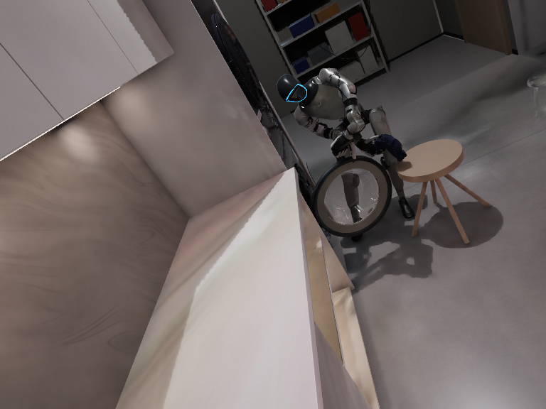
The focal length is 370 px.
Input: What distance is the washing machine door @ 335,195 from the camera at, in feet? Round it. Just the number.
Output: 6
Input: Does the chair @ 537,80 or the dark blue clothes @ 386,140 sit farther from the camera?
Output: chair
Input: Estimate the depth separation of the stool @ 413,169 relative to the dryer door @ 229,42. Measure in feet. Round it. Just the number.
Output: 1
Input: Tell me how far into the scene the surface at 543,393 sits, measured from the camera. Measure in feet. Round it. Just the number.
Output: 4
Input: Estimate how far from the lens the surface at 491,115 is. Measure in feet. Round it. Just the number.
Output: 9
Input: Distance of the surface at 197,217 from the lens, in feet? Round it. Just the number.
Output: 6
